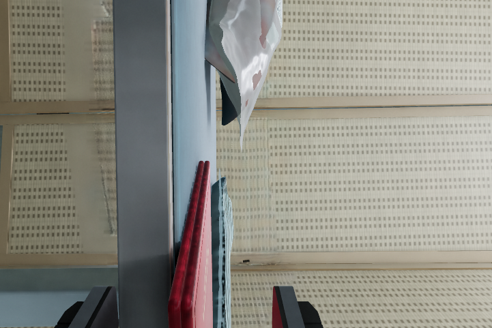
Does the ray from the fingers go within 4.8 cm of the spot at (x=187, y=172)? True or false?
true
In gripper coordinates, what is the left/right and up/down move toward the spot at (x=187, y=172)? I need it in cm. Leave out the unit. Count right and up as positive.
-1.0, 2.7
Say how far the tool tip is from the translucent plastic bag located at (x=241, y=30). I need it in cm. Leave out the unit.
33.2
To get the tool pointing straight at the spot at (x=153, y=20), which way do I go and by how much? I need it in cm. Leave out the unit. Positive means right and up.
-1.9, 10.5
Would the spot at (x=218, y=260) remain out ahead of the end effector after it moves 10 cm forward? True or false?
true
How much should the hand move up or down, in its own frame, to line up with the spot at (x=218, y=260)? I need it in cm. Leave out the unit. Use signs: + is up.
-17.4
